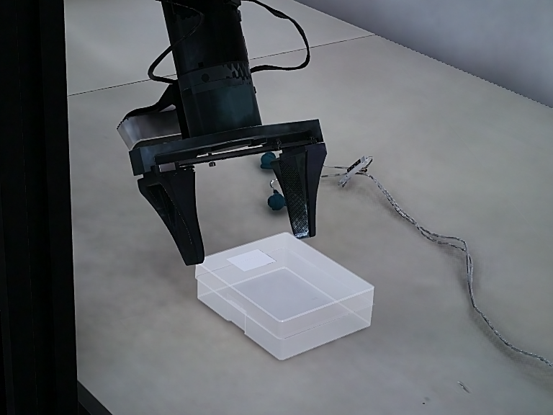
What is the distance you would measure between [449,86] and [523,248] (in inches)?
15.82

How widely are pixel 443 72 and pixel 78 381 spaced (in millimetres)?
753

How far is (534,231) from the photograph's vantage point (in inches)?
41.31

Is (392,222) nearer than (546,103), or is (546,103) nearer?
(392,222)

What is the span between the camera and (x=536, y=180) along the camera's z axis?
1.149m

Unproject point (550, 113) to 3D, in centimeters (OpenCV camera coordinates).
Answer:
(30.5, -10.5, 131.4)

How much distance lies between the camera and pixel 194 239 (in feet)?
2.869

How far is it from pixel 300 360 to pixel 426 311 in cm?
12.5

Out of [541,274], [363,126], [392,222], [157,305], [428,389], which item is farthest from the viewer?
[363,126]

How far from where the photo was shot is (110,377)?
0.818 meters

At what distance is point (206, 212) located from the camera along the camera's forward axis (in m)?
1.054

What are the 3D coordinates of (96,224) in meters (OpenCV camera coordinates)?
(-0.157, 0.015, 1.024)

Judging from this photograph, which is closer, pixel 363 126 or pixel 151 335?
pixel 151 335

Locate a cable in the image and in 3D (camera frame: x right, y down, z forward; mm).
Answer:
[500, 336], at (166, 96, 876)

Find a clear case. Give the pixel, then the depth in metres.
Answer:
(274, 273), 0.889 metres

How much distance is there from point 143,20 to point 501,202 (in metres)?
0.641

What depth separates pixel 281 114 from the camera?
4.181 feet

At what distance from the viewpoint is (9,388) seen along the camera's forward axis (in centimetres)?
51.2

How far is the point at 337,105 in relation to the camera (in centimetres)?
130.7
